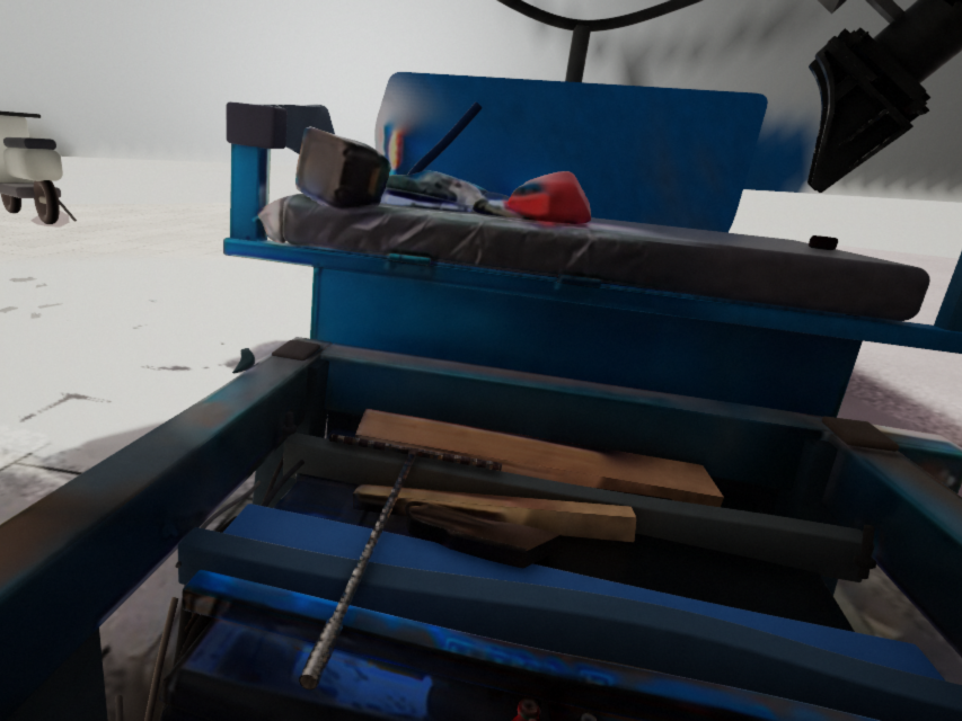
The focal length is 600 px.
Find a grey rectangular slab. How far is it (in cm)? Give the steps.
Pixel: (321, 227)
Edges: (264, 207), (926, 290)
Size in the image = √((926 - 264)² + (290 - 207)²) = 667 px
Actual size ≈ 75.3 cm
Depth = focal length × actual size / size in the image = 600 × 75.3 / 667 = 67.7 cm
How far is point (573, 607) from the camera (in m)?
0.389
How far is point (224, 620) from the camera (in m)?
0.402
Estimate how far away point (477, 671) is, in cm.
36.4
